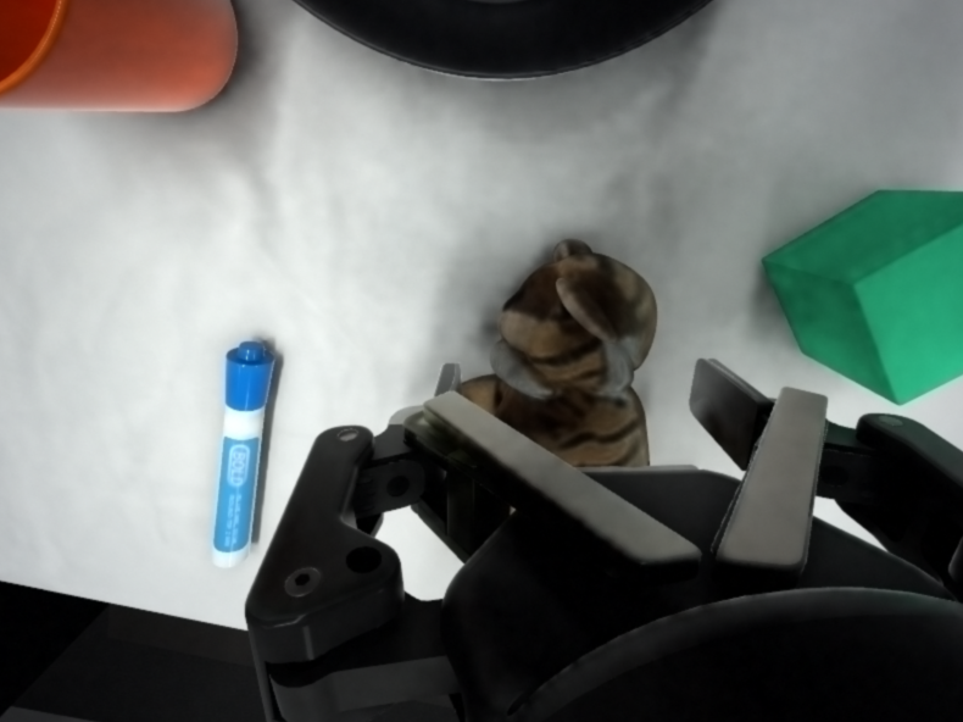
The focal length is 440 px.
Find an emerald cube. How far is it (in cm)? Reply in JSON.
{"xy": [896, 268], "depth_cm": 14.2}
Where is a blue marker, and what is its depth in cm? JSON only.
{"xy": [232, 489], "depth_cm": 21.0}
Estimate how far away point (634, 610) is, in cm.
6.8
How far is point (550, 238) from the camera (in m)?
0.19
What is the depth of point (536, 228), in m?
0.19
